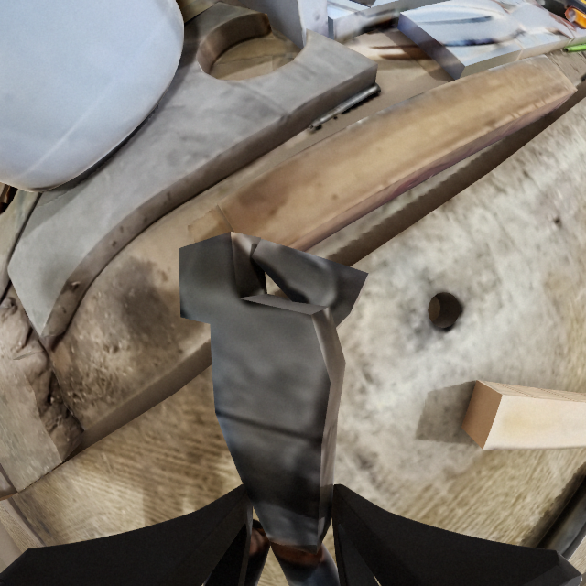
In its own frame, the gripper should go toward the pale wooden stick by 5 inches to the right and 1 inch up.
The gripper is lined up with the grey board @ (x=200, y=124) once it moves 2 inches to the left and 7 inches up.
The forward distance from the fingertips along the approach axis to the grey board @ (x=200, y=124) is 2 inches.
